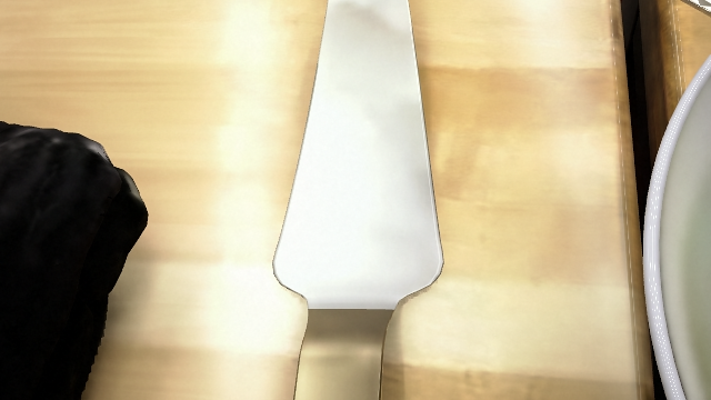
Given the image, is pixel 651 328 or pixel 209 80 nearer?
pixel 651 328

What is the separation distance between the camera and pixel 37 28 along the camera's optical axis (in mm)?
286

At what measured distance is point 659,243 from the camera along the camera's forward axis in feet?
0.39

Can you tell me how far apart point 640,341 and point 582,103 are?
0.08m

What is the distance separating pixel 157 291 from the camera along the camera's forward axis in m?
0.22

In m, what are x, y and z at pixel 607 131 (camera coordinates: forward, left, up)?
(0.221, -0.078, 0.021)

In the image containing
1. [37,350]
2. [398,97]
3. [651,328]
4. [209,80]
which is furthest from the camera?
[209,80]

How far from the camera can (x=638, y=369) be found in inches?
7.22

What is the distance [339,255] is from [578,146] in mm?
81

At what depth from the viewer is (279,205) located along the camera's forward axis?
22.6 centimetres

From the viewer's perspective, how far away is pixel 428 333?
19.7 cm

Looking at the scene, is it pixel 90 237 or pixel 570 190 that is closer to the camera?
pixel 90 237

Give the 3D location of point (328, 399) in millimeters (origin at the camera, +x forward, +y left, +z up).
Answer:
(176, 7, -49)

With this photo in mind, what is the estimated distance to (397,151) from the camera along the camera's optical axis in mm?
225

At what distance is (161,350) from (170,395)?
1.4 centimetres

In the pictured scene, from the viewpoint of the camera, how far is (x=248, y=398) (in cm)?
19.5

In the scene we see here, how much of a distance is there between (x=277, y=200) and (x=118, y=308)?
0.06 metres
